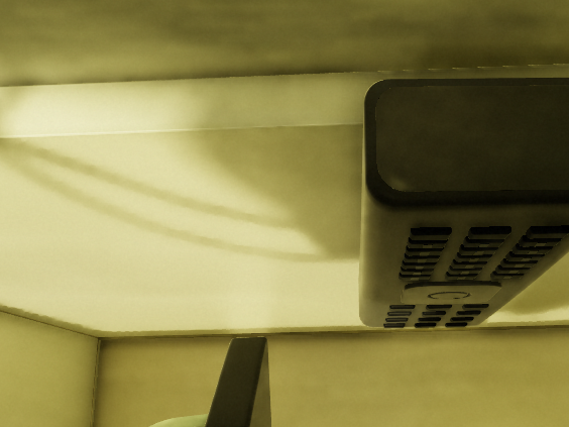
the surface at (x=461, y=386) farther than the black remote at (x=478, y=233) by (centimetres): 36.6
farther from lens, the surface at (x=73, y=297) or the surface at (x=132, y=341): surface at (x=132, y=341)
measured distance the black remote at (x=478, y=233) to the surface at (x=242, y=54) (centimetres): 6.3
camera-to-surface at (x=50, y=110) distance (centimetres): 17.8
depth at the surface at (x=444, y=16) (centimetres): 14.6
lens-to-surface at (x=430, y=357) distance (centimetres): 52.8
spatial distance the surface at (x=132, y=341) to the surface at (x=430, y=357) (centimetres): 21.5
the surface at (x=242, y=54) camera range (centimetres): 16.4
